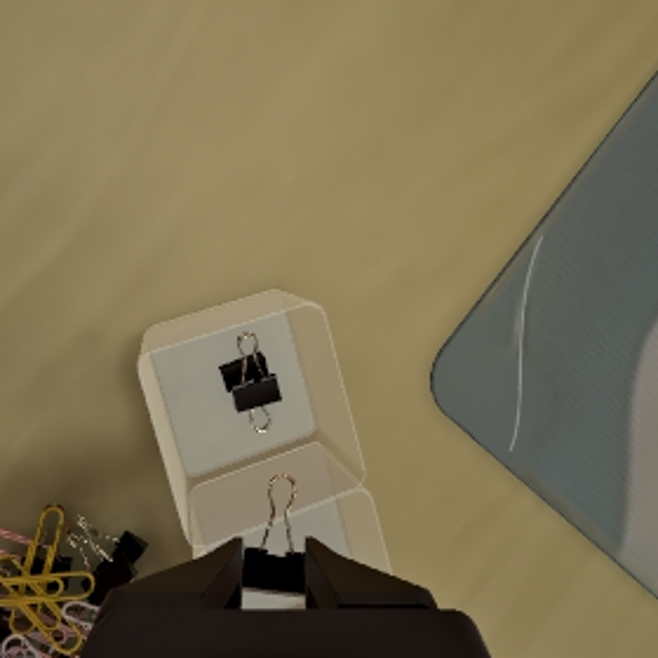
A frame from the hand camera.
**Compute the depth of the point at (x=583, y=313) in camera coordinates. Roughly is fine. Say it as you would aloud.**
Thirty-three centimetres.

**I'm wondering how far the point at (x=583, y=313) is from the binder clip located at (x=273, y=572). Roughly is fine. Say it as you would aloud.**
Twenty-one centimetres.

**Which is nearer in depth, the binder clip located at (x=273, y=572) or the point at (x=182, y=304)?**
The binder clip located at (x=273, y=572).

**Along the viewing direction, how far away is the point at (x=403, y=318)? Roughly is fine. Say it as you would aloud.**
Thirty centimetres.

**how much deeper in the frame is the point at (x=612, y=200) than the point at (x=170, y=210)
Roughly is fine. Say it as you would aloud.**
Seven centimetres.

**What's the depth of the point at (x=334, y=318) in this frame? Roughly is fine. Say it as you would aloud.**
Twenty-nine centimetres.

**The point at (x=12, y=518) closer than 20 centimetres to the lens? Yes or no?**
No.

